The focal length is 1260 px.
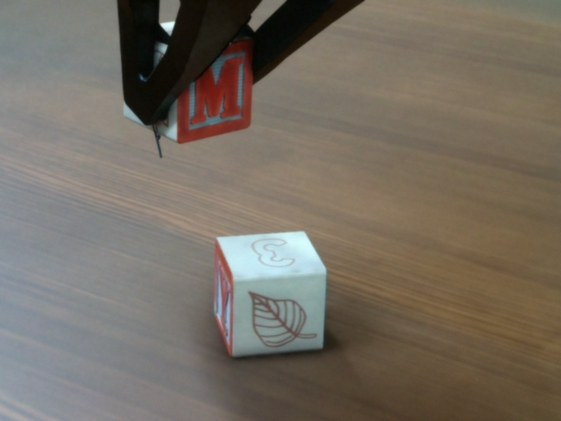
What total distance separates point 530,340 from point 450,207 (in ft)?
0.35

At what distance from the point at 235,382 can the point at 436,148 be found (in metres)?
0.22

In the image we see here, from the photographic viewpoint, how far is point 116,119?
23.49 inches

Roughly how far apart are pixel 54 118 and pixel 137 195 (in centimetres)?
9.9

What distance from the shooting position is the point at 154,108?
1.284 feet

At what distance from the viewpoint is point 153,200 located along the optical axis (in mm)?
512

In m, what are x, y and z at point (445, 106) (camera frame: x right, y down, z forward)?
(0.082, -0.052, 0.629)

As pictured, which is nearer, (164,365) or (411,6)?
(164,365)

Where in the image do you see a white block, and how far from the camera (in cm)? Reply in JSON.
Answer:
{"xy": [272, 300], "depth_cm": 39.5}

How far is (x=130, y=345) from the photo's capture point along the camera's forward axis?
0.41 meters

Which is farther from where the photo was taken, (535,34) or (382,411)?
(535,34)

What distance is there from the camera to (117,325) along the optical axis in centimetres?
41.8

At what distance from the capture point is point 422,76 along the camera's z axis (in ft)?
2.20

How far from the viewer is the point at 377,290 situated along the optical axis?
447 millimetres

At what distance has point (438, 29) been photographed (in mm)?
755

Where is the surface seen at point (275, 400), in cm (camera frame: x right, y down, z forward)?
(-0.1, 5.7, 38.0)

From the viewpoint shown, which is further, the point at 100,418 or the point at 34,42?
the point at 34,42

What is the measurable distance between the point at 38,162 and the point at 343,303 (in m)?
0.17
